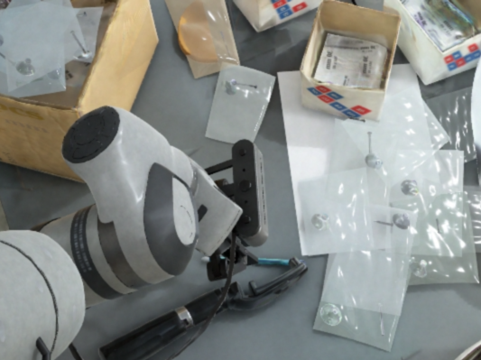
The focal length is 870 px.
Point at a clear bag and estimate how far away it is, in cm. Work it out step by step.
Location: (242, 103)
Opposite edges: (214, 99), (265, 111)
Span in the image = √((265 - 214)² + (111 - 99)²) = 52 px
True span ≈ 7.9 cm
Depth = focal length × true span / span in the image = 870 × 7.9 / 52 = 132.2 cm
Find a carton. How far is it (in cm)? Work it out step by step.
Location: (343, 53)
Opposite edges: (335, 114), (359, 6)
Span in the image = √((359 - 335)² + (114 - 6)²) = 111 px
True span ≈ 16.3 cm
Depth = focal length × true span / span in the image = 870 × 16.3 / 111 = 127.8 cm
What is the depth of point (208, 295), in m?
1.145
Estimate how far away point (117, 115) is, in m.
0.851
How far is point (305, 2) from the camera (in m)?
1.368
